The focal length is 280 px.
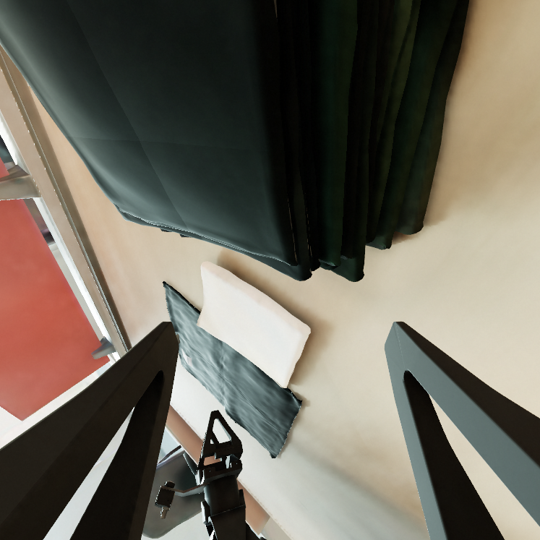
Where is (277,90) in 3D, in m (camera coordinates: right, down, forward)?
(0.002, -0.057, 0.091)

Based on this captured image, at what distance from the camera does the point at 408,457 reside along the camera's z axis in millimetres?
309

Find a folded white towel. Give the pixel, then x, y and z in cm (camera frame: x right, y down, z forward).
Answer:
(285,343), at (1.8, 8.5, 32.7)

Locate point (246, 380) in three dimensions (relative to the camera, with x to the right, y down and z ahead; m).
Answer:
(-0.041, 0.193, 0.497)

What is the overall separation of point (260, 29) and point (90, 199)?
60.3cm

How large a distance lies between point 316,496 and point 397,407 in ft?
2.094

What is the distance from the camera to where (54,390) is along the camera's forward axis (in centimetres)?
99.0

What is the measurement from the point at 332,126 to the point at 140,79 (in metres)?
0.079

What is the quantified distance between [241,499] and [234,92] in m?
0.585

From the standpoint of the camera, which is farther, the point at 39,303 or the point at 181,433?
the point at 181,433

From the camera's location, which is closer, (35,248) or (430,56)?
(430,56)

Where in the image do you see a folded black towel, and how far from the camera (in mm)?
(428, 65), 130 mm

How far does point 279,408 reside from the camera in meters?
0.454

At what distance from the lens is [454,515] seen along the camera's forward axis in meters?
0.070

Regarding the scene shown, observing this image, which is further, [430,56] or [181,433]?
[181,433]

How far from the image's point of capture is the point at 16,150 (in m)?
0.549

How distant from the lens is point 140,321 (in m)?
0.802

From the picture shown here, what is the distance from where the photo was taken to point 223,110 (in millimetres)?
102

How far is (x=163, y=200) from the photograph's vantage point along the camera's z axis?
17.0 centimetres
